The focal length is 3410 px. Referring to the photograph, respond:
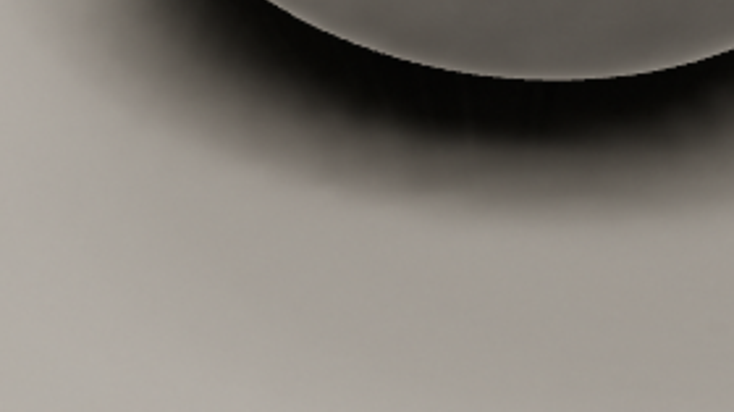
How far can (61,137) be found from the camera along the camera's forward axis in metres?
0.61

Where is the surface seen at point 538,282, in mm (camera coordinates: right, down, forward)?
(30, 13, 594)

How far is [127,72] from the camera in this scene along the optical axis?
2.076ft

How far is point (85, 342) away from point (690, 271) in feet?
0.35

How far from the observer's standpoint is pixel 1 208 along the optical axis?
598mm

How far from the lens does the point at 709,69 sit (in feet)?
2.13

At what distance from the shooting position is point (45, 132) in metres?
0.62

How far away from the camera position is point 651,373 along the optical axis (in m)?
0.58

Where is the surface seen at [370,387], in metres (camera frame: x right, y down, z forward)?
(0.001, 0.030, 0.568)

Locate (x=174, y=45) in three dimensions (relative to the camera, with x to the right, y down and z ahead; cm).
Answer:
(-3.6, -3.0, 64.1)

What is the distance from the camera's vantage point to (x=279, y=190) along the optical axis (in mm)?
608

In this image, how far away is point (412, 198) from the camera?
0.61m

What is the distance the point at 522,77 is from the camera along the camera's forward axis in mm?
616
